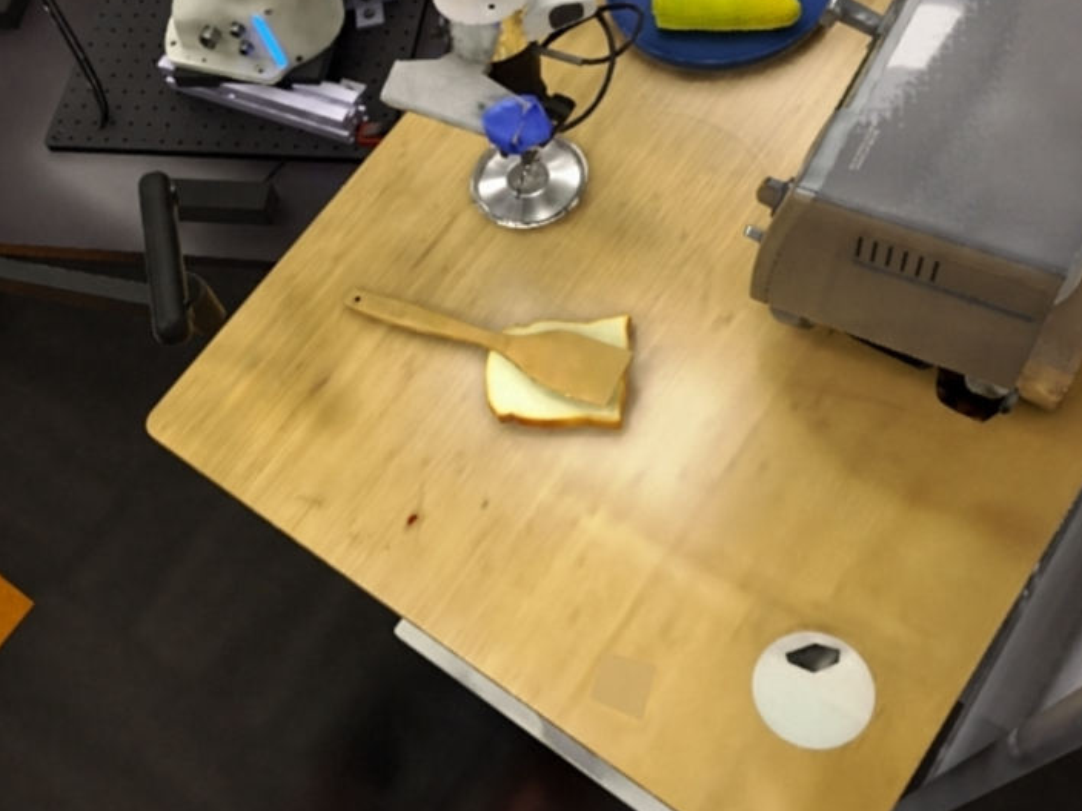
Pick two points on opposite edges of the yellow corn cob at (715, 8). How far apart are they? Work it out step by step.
True span: about 15.1 cm
Edges: (651, 6), (800, 12)
Span in the image = sqrt((800 - 651)^2 + (12 - 6)^2) = 149 px
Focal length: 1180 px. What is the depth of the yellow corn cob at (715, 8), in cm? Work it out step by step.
Distance = focal length * true span / span in the image = 1180 * 15.1 / 149 = 119.6 cm
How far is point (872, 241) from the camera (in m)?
0.866
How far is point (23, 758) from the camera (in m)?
1.925
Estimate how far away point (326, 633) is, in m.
1.916
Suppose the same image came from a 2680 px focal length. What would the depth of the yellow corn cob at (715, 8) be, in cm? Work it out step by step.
Distance = focal length * true span / span in the image = 2680 * 15.1 / 149 = 271.6 cm
